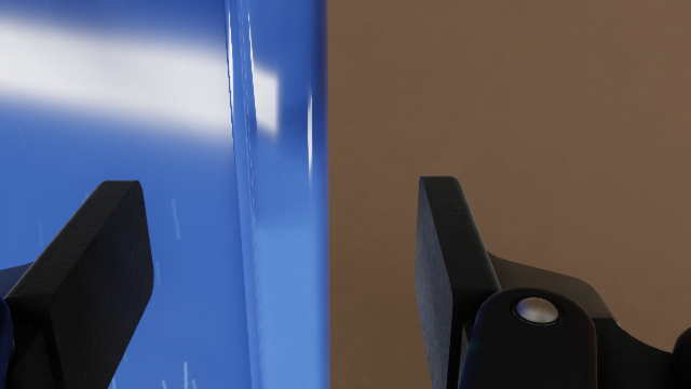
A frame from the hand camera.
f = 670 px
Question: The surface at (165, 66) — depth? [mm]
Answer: 146 mm.

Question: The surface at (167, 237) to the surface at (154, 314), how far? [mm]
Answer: 25 mm.

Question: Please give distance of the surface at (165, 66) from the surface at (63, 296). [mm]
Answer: 77 mm.

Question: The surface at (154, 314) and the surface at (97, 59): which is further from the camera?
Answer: The surface at (154, 314).

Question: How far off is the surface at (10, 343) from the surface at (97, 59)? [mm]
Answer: 94 mm.

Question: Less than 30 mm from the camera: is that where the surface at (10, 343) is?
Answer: No.

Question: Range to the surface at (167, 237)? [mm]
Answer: 165 mm.

